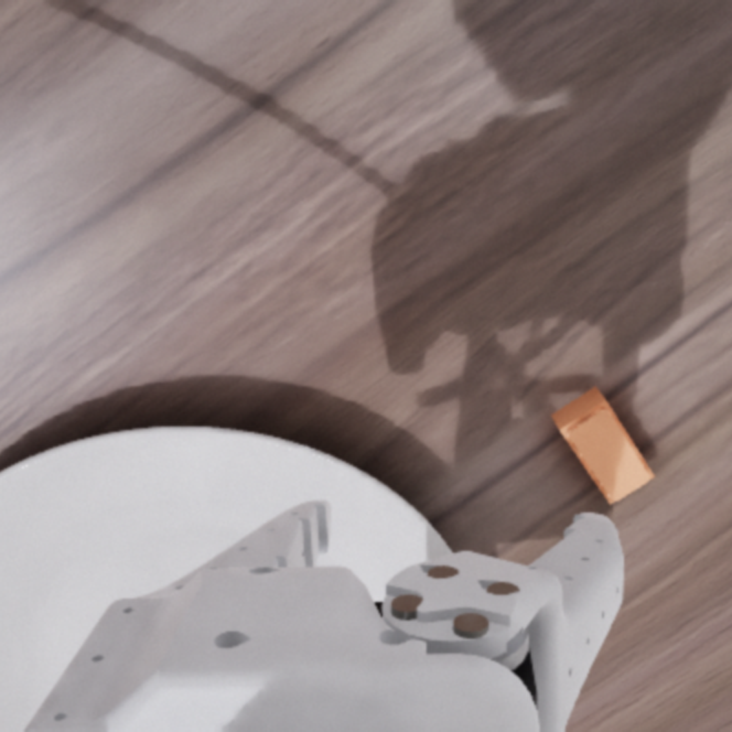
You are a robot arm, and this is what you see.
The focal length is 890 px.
Q: the orange block @ (613, 443) how wide
(in millimeters) Just the number.
A: 16
Q: Work out how far the orange block @ (613, 443) is from the camera's viewpoint. (in millimeters) Just the number.
A: 260
Q: how long the orange block @ (613, 443) in real life
(in millimeters) Just the number.
A: 33
